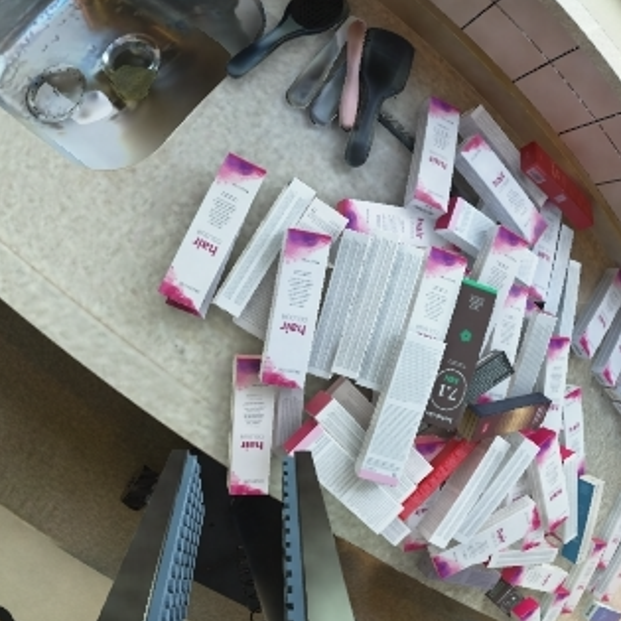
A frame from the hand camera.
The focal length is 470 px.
sensor-to-point at column 0, row 280 distance (m) = 0.45
sensor-to-point at column 119, row 261 distance (m) = 0.49
sensor-to-point at column 616, row 156 distance (m) = 0.54
